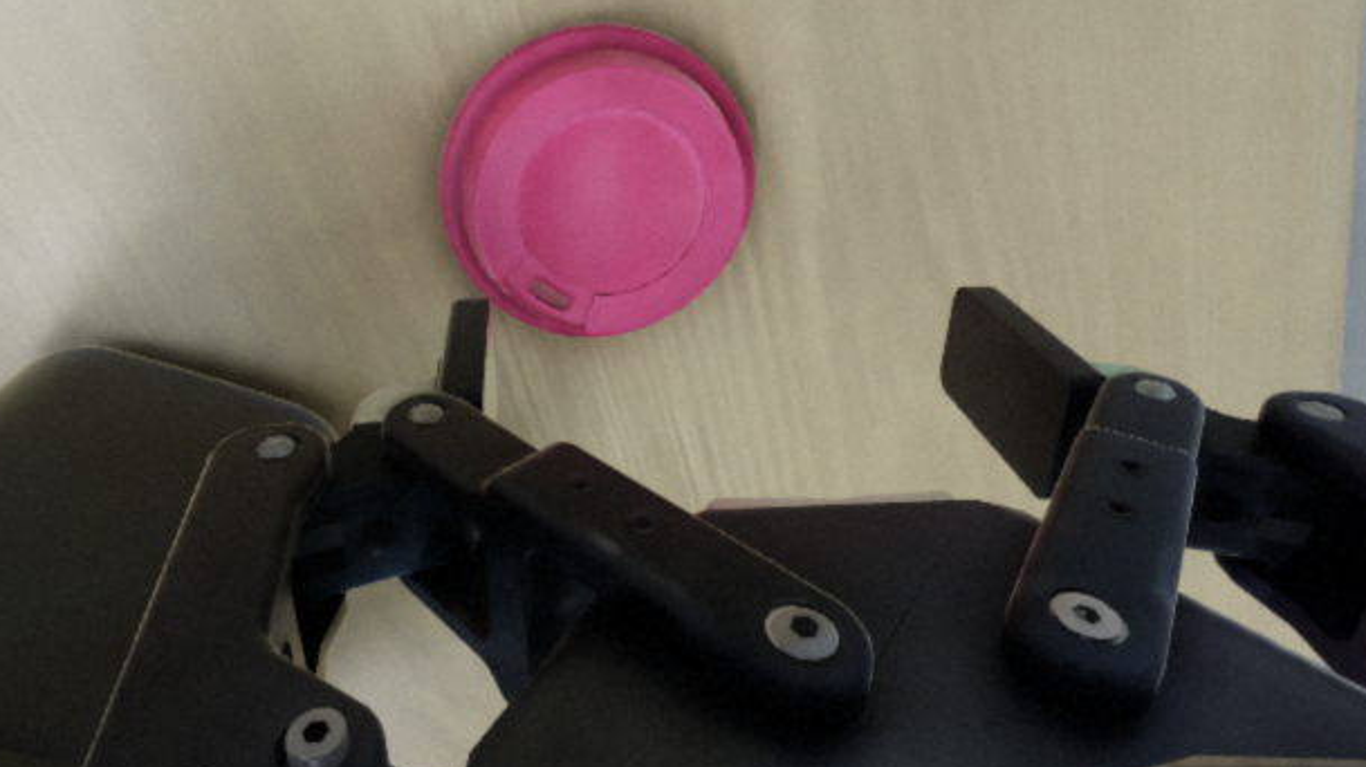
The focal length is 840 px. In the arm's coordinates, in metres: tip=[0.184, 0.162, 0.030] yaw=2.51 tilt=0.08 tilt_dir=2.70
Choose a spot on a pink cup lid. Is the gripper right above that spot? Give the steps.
Pink cup lid: pixel (651, 182)
Where the gripper would land: (635, 200)
Error right in the image ≈ 0.004 m
Error up in the image ≈ 0.006 m
Image right, in the arm's axes = (cos(yaw), sin(yaw)) = (cos(2.51), sin(2.51)) = (-0.807, 0.590)
Image up, in the arm's axes = (-sin(yaw), cos(yaw)) = (-0.590, -0.807)
Move = error right × image right + error up × image up = 0.004 × (-0.807, 0.590) + 0.006 × (-0.590, -0.807) = (-0.007, -0.002) m
New position = tip + move = (0.184, 0.162) + (-0.007, -0.002) = (0.177, 0.160) m
Distance to move = √((-0.007)² + (-0.002)²) = 0.007 m
Lined up (within 0.02 m)? 0.007 < 0.02, so yes
